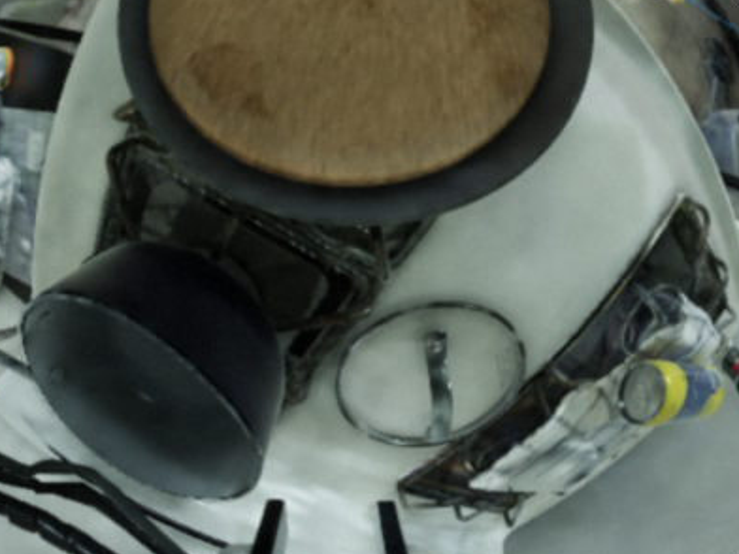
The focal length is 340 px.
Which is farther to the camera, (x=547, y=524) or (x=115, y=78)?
(x=547, y=524)

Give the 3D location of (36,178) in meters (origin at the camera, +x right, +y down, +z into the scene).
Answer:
(-0.511, -0.158, 0.324)

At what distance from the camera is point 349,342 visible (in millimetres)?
256

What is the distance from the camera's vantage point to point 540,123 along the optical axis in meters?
0.123

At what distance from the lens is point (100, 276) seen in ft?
0.390

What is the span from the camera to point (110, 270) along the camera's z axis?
0.125 m

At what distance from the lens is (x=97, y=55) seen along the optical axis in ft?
0.470

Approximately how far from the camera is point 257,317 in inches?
6.83

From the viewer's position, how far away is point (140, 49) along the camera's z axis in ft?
0.333

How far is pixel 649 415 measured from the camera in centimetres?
19.2

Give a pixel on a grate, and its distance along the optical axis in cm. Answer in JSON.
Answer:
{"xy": [347, 317], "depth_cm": 20.4}

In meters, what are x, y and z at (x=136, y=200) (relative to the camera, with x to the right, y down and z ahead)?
(-0.181, -0.061, 0.216)

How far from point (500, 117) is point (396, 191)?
5.7 centimetres

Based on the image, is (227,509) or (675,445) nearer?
(227,509)

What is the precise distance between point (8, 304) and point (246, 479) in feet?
2.304

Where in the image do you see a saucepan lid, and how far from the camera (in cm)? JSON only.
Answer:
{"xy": [453, 372], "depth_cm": 25.0}

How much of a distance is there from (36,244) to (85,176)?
0.295 ft

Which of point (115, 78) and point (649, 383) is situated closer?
point (115, 78)

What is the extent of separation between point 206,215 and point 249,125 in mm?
133

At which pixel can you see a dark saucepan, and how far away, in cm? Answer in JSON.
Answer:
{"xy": [134, 311], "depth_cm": 11.1}
